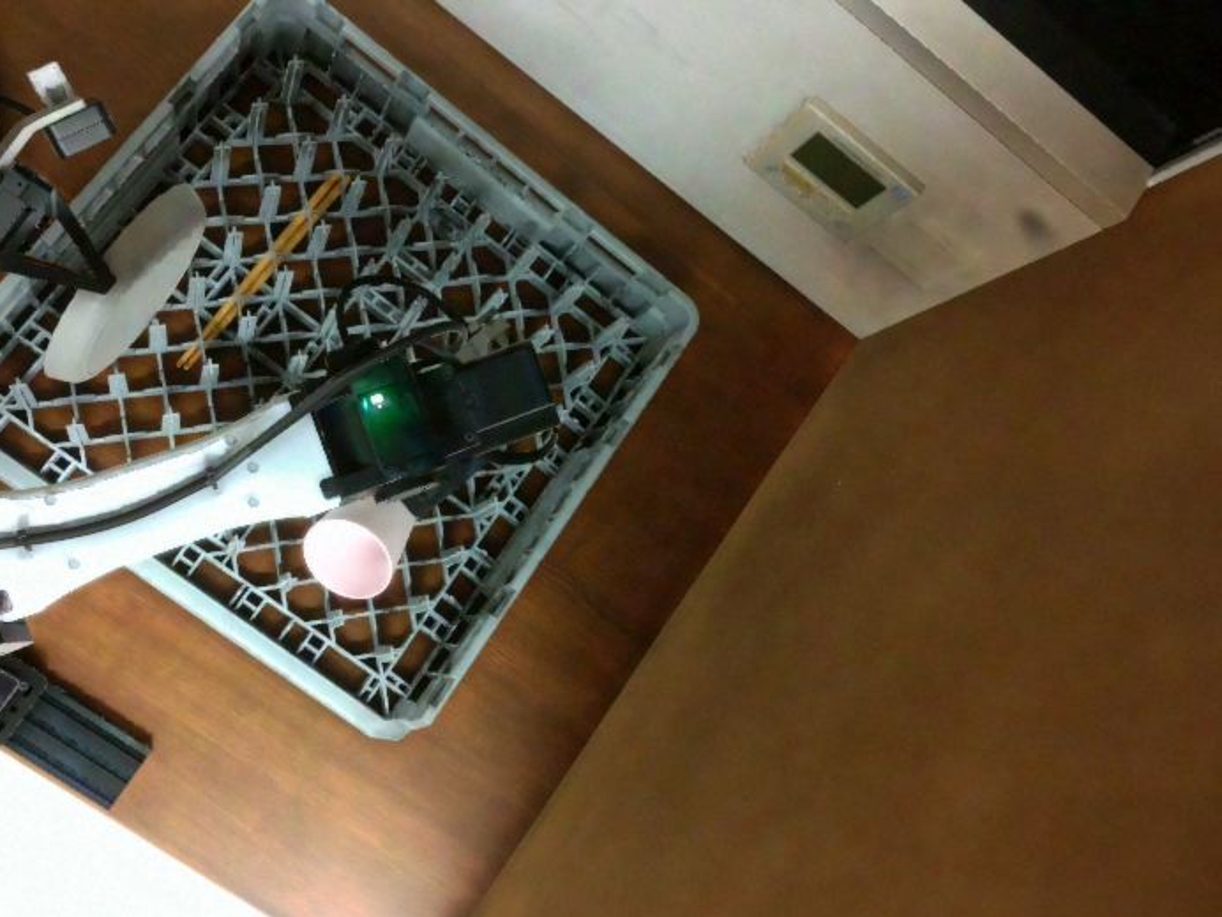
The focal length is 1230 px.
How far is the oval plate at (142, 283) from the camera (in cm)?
92.5
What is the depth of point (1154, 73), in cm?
89.5
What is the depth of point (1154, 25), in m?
0.862
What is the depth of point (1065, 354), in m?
0.894
